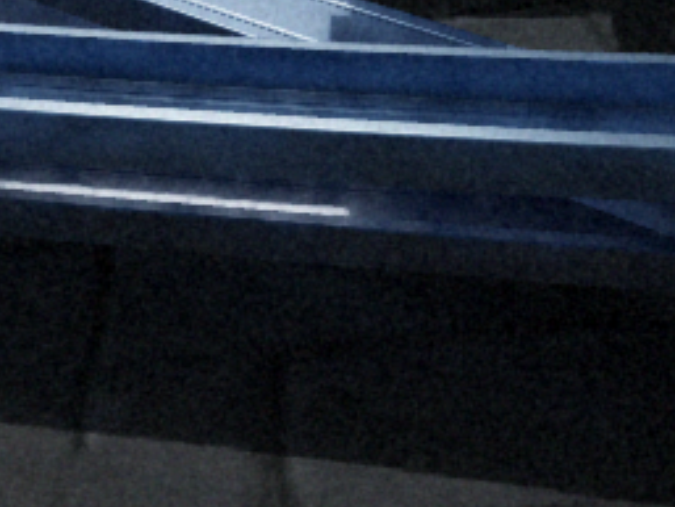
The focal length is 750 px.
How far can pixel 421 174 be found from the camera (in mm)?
361

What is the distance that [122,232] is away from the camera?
42.7 centimetres

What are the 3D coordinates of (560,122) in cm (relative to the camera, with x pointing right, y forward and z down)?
(11.7, 39.9, -6.9)

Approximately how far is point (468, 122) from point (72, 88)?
223 millimetres

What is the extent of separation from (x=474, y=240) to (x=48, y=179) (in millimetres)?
270

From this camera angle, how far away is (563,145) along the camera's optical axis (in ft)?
1.114

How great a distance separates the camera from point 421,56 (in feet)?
1.299

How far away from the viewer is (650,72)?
390mm

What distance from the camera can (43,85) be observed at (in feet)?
1.385

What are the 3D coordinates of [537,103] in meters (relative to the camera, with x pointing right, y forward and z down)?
(0.107, 0.410, -0.081)

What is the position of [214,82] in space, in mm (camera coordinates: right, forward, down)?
(-70, 422, -97)

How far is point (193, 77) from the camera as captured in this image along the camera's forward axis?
16.57 inches

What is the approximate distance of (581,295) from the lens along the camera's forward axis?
0.461m

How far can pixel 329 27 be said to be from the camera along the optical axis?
0.459 m
